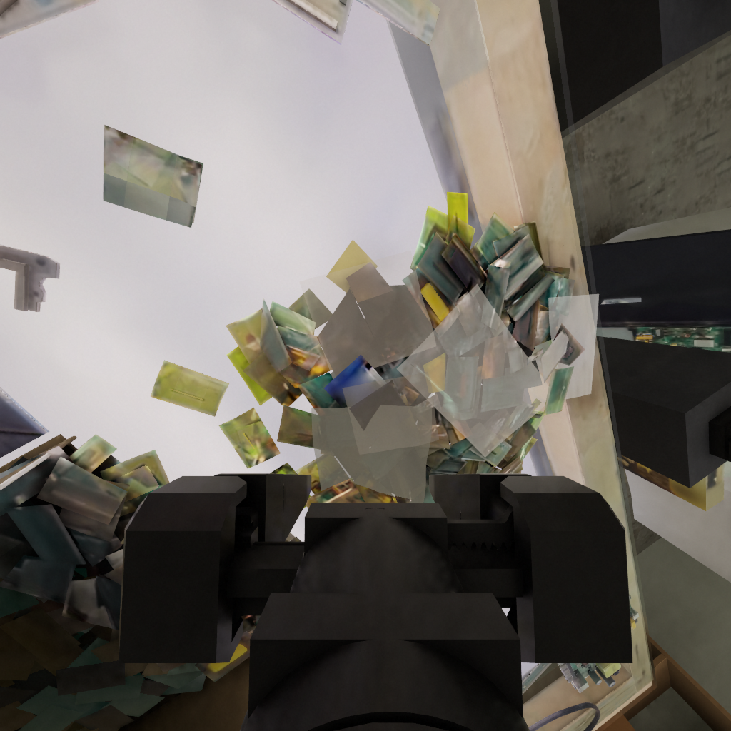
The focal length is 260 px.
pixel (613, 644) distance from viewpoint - 8.8cm
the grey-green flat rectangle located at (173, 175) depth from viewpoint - 14.7cm
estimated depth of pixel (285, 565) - 9.7cm
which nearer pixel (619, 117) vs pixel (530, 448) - pixel (530, 448)
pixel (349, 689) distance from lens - 3.9cm
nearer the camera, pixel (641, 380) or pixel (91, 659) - pixel (91, 659)
